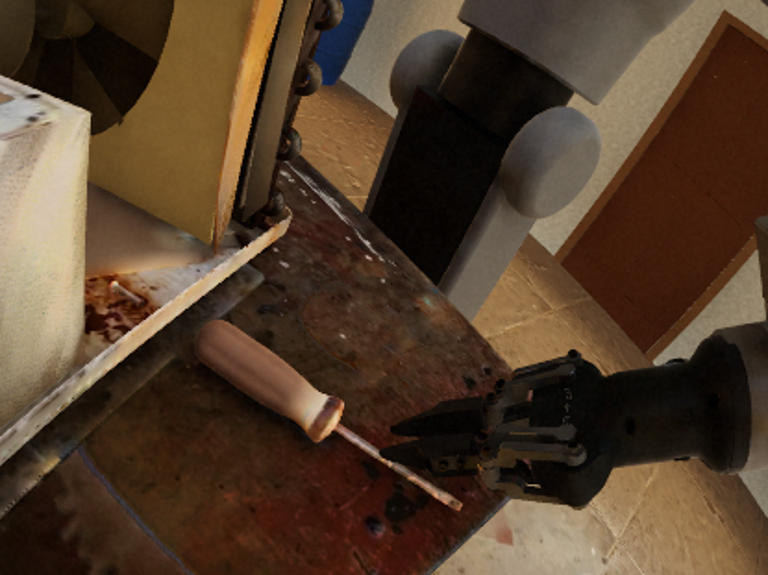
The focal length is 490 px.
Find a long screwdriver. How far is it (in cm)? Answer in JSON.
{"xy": [298, 398], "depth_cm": 29.2}
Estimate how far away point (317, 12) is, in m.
0.250
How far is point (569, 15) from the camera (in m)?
0.364
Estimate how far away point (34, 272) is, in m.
0.157
